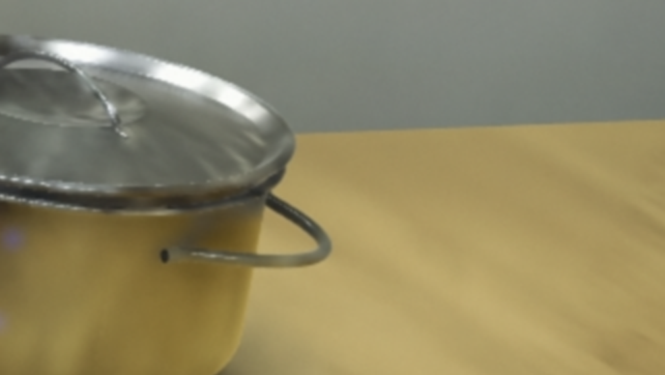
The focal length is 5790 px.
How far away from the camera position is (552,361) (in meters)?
1.495

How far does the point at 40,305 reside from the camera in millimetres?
1384

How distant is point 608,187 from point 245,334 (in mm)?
199

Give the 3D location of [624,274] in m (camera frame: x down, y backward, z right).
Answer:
(0.024, -1.572, 0.079)

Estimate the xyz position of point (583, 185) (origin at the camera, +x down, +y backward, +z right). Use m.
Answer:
(-0.001, -1.641, 0.071)

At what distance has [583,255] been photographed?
62.26 inches

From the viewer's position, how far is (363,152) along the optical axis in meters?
1.636

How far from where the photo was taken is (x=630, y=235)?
160.6cm

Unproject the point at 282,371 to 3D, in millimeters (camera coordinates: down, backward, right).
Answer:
(46, -1454, -12)

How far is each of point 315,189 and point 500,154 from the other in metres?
0.079

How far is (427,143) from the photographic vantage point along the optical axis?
5.425ft

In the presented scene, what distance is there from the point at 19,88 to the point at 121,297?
7.6 centimetres

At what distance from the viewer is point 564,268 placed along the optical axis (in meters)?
1.569

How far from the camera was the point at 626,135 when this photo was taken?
1.693 meters

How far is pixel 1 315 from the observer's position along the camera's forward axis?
1384mm

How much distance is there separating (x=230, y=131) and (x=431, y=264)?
0.132 meters
